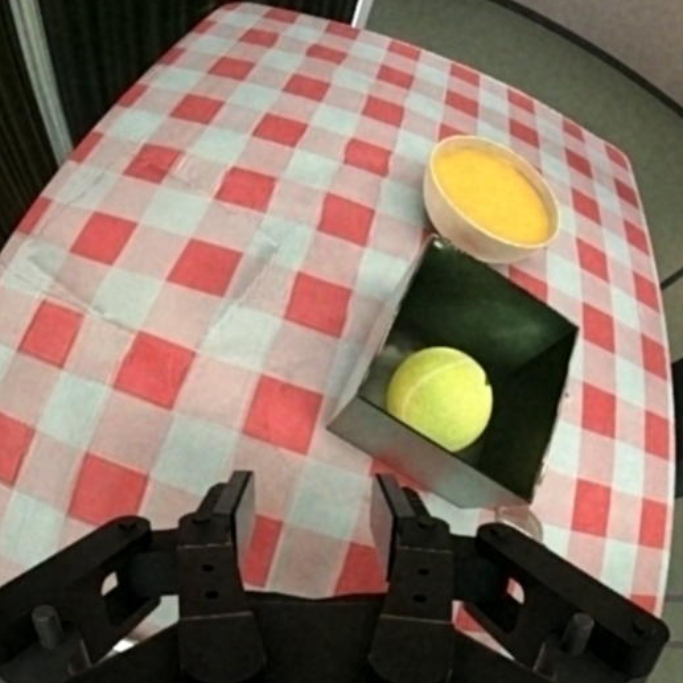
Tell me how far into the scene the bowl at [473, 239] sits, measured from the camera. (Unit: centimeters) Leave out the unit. 30.0
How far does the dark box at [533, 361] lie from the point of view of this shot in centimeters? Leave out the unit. 27.7
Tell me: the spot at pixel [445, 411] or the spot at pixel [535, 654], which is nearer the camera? spot at pixel [535, 654]
